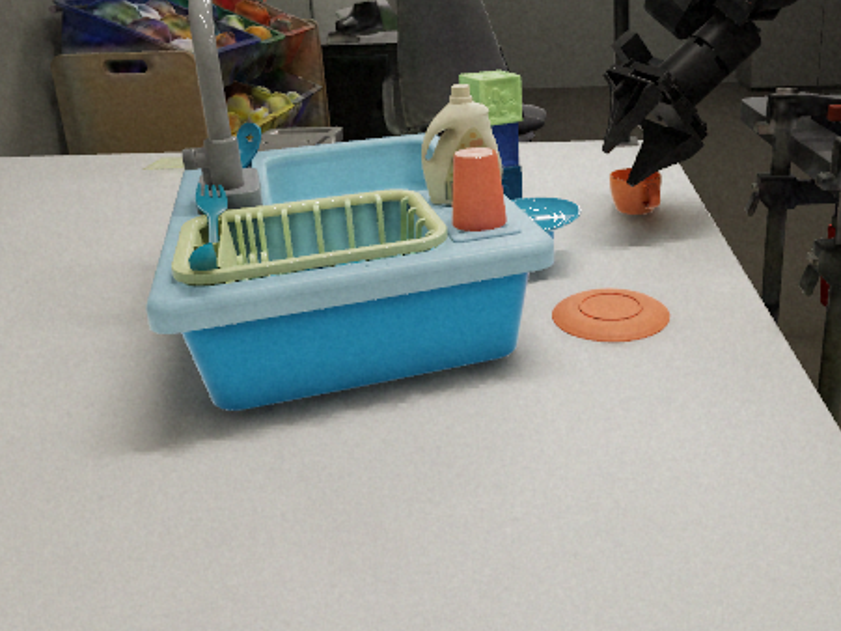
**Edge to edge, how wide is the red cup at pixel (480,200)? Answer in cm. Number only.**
3.5

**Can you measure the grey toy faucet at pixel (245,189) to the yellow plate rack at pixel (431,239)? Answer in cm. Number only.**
19.9

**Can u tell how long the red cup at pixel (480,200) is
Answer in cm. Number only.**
6.1

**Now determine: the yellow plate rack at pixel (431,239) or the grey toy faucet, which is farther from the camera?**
grey toy faucet

